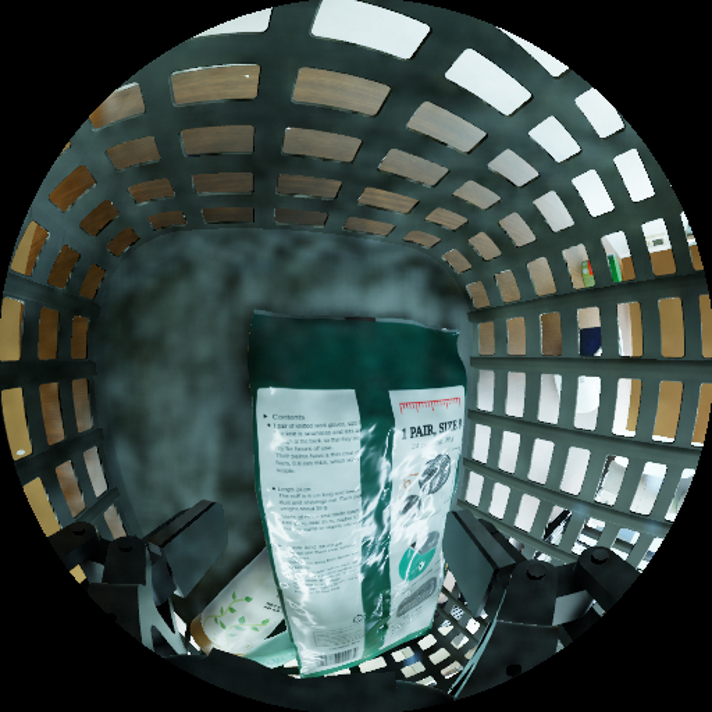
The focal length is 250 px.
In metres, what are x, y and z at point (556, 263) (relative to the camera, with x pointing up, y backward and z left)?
(0.045, -0.087, -0.098)

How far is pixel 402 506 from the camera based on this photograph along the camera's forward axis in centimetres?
12.5

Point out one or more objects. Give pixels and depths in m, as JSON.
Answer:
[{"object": "white tube", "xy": [252, 593], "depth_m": 0.089}, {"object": "grey plastic basket", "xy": [177, 385], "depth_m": 0.108}]

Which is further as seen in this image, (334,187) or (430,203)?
(334,187)

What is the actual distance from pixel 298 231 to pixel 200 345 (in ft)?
0.258

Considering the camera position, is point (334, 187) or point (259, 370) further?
point (334, 187)

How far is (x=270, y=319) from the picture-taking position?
120 mm

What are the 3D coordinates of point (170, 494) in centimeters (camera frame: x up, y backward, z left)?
(-8.4, -10.3, 11.2)

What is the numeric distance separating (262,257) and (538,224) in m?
0.143

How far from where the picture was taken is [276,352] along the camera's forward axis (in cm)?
11.3

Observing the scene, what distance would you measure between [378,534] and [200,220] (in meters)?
0.189

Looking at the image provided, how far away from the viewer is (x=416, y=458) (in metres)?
0.129

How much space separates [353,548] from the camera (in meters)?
0.105

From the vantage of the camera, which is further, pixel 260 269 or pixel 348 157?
pixel 348 157

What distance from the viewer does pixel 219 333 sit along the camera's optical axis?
0.381ft

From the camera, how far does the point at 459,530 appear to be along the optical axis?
61 millimetres

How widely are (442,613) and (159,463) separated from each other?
277 mm

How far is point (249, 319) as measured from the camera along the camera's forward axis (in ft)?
0.399
